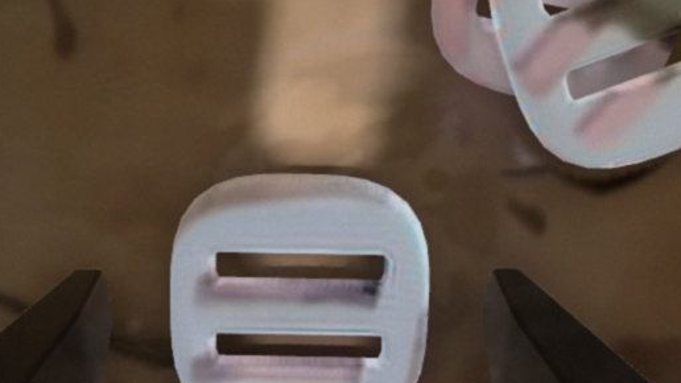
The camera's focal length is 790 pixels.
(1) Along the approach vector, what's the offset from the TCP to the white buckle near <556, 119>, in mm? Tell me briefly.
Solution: About 17 mm.
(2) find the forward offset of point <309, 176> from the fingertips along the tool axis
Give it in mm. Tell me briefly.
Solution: Roughly 17 mm.
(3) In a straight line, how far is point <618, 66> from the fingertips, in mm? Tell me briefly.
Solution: 64 mm from the fingertips.
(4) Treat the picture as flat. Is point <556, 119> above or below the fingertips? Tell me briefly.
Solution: Point <556, 119> appears above the fingertips in the picture.
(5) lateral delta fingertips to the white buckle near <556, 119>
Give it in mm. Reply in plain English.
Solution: 41 mm to the right to line up with the white buckle near <556, 119>.
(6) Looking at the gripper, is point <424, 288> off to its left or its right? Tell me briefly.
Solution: Right for point <424, 288>.
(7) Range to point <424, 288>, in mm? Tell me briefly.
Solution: Somewhere near 132 mm.
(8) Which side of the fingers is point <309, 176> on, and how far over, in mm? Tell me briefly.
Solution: 2 mm to the right, more or less.
